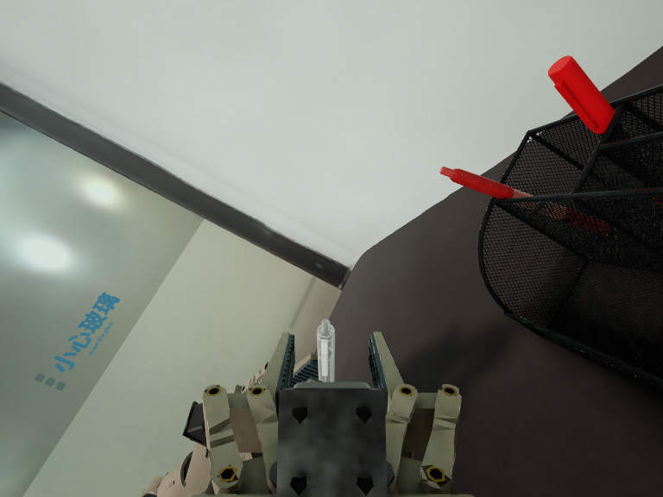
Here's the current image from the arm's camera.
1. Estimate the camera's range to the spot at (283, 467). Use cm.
8.4 centimeters
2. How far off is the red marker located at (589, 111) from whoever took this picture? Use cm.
18.9 centimeters
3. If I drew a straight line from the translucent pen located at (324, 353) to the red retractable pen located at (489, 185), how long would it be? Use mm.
166 millimeters
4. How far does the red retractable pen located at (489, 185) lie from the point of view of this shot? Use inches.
9.7 inches
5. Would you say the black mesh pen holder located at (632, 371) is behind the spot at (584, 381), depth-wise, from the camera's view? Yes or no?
No
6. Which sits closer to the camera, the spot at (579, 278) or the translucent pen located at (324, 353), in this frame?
The translucent pen located at (324, 353)
